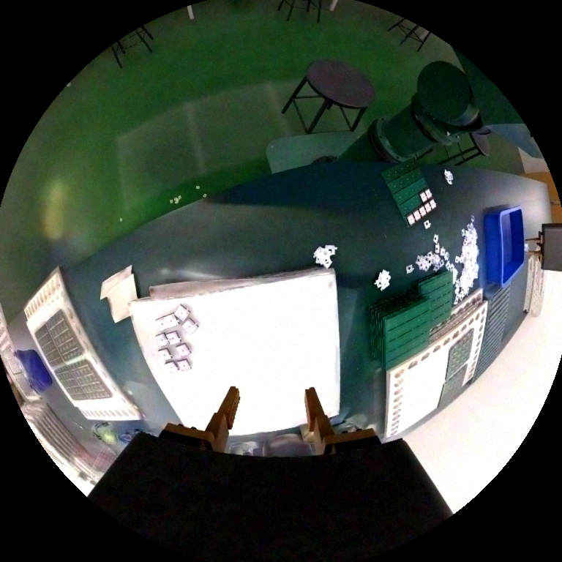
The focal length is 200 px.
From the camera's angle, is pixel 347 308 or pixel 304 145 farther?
pixel 304 145

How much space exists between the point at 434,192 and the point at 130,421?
3.043ft

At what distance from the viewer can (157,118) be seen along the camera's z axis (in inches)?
31.08

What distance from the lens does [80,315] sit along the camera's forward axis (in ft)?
0.88

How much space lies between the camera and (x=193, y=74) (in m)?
0.74

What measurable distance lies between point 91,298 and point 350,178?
0.53m

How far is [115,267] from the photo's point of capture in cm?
26.7

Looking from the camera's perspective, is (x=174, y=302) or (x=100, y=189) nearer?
(x=174, y=302)

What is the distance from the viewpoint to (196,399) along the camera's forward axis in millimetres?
267

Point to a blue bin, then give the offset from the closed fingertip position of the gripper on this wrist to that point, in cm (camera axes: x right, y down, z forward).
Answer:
(506, 255), offset (83.3, -18.0, 25.4)

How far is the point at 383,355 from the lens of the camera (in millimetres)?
319

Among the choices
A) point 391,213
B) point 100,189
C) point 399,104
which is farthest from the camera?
point 399,104

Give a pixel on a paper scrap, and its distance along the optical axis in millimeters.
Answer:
(124, 295), 271 millimeters

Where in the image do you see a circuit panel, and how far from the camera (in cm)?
[97, 386], 28.6 cm

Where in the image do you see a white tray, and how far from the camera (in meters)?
[56,289], 0.237 meters

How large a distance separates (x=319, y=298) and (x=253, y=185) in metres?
0.19

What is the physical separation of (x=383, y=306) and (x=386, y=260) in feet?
0.27

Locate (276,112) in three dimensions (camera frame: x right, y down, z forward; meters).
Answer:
(-0.028, -0.996, 0.888)

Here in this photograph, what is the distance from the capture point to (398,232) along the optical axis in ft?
1.04

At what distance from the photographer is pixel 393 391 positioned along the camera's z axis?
34.8 centimetres

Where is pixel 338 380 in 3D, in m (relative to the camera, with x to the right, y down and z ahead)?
(0.097, 0.168, 0.301)
